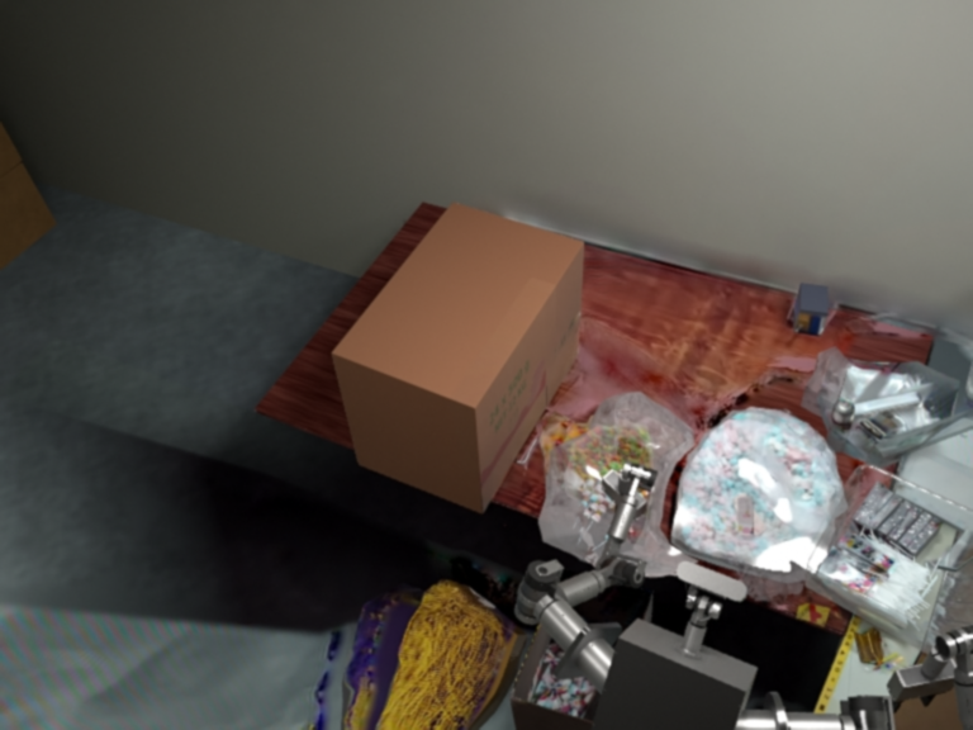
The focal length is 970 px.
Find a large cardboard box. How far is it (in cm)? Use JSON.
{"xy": [436, 425], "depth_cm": 283.8}
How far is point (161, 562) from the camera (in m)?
3.840
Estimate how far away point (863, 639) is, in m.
2.686
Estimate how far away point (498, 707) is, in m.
3.307
